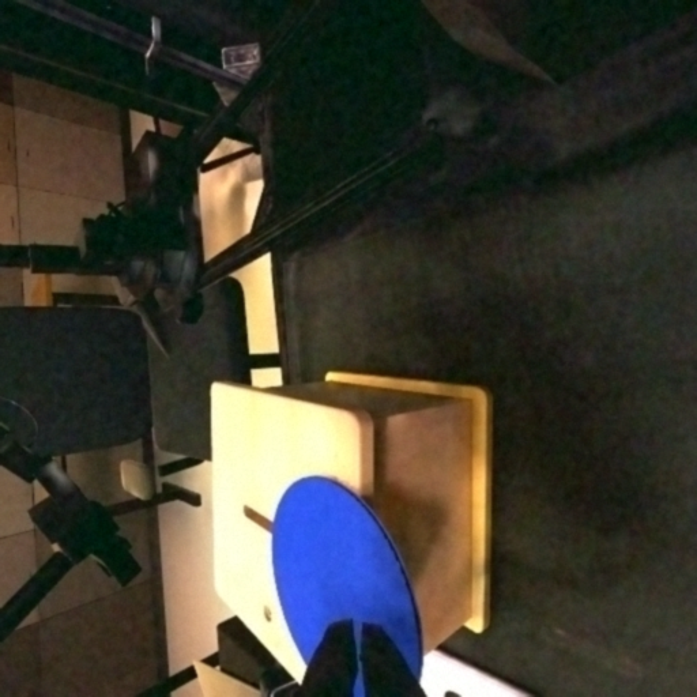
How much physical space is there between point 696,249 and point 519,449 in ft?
0.416

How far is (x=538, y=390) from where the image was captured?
0.227 m

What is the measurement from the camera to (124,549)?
43.5cm

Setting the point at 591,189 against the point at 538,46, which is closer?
the point at 538,46

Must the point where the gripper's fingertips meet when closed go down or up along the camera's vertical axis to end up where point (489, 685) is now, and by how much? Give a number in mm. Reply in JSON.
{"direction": "down", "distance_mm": 102}

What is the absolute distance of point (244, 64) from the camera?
39.3cm

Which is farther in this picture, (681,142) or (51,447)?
(51,447)

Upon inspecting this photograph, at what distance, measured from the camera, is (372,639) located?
0.130m

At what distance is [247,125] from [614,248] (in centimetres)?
40.0

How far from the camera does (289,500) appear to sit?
211mm

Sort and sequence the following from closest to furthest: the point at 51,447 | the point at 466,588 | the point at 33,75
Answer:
1. the point at 466,588
2. the point at 33,75
3. the point at 51,447

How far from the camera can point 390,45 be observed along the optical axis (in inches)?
11.83

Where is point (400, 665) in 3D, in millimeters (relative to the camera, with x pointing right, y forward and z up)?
(15, 118, -90)

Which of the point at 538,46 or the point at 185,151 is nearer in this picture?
the point at 538,46

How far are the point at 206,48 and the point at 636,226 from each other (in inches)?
15.71

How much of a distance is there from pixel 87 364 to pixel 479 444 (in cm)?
131.7

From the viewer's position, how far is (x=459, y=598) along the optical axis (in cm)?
24.3

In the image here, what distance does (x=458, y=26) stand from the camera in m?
0.176

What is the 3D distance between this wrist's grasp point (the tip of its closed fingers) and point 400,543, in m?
0.069

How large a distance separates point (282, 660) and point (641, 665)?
7.03 inches

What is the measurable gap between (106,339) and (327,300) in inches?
46.08

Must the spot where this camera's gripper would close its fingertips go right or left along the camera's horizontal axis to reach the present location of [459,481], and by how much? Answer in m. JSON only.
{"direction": "right", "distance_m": 0.061}

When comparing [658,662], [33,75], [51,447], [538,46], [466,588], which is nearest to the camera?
[538,46]

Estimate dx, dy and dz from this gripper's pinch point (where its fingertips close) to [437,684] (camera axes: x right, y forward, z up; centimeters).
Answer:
(5.6, 13.4, -12.4)

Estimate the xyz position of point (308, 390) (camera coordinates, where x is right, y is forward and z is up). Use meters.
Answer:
(-0.028, 0.292, -0.029)

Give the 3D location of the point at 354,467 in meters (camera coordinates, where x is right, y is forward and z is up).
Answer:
(0.003, 0.178, -0.051)

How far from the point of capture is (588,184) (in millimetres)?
205
